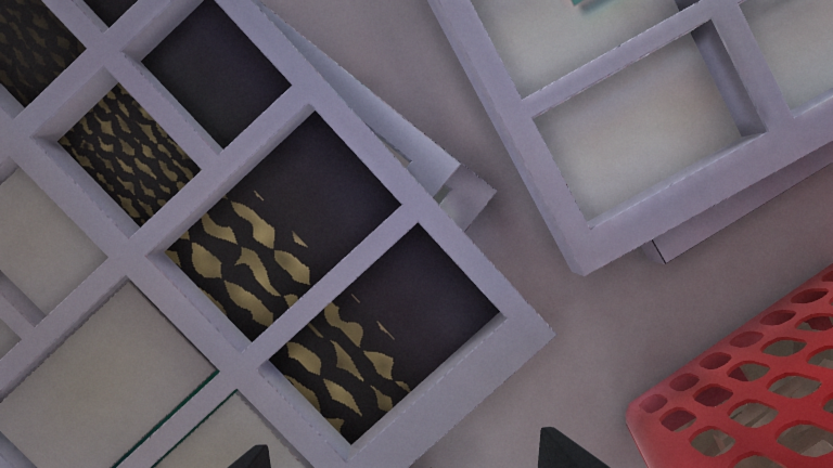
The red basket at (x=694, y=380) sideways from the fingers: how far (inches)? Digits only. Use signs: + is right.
+6.0
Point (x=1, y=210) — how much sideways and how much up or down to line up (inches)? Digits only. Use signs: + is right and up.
-6.6, +1.5
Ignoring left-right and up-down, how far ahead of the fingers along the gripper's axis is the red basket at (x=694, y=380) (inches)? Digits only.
4.1
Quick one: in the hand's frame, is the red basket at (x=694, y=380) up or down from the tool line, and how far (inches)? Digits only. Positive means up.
-2.2
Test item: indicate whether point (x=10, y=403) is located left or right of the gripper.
left
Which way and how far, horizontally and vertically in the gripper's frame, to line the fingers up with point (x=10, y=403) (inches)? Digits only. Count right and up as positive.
-6.6, -1.6
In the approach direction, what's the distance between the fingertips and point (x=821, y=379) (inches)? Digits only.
1.8
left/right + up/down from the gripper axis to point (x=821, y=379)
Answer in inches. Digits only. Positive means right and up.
+6.0, -0.5
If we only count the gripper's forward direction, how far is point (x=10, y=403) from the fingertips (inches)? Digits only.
3.0
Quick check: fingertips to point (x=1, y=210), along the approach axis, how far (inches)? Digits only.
3.8
